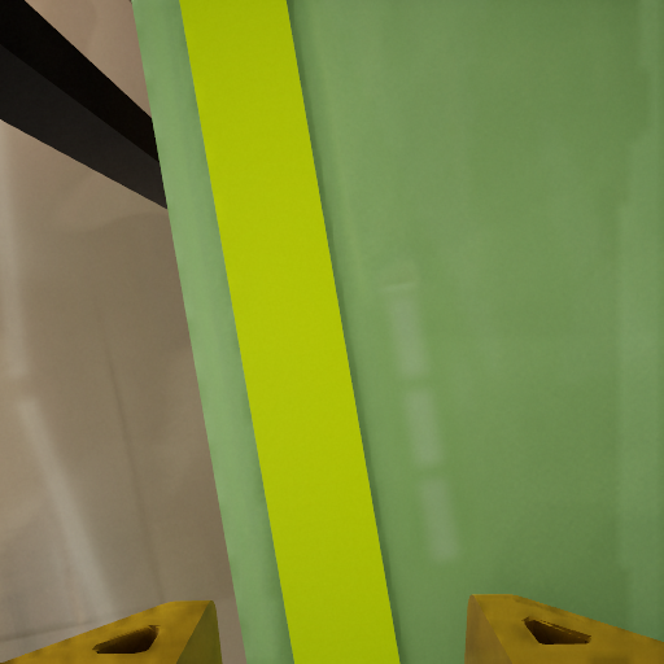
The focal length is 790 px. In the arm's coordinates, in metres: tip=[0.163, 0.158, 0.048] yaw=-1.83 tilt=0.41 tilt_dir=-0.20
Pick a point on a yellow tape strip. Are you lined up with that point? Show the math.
Yellow tape strip: at (263, 62)
Spot straight below the gripper: (349, 532)
Gap right in the image ≈ -0.012 m
Gap up in the image ≈ 0.082 m
Image right, in the arm's axes = (cos(yaw), sin(yaw)) = (cos(-1.83), sin(-1.83)) = (-0.256, -0.967)
Image up, in the arm's axes = (-sin(yaw), cos(yaw)) = (0.967, -0.256)
Move = gap right * image right + gap up * image up = -0.012 * (-0.256, -0.967) + 0.082 * (0.967, -0.256) = (0.082, -0.009) m
Target = tip + move = (0.163, 0.158) + (0.082, -0.009) = (0.245, 0.149) m
Distance to move = sqrt(0.082^2 + (-0.009)^2) = 0.082 m
Lined up (within 0.02 m)? 0.082 >= 0.02, so no
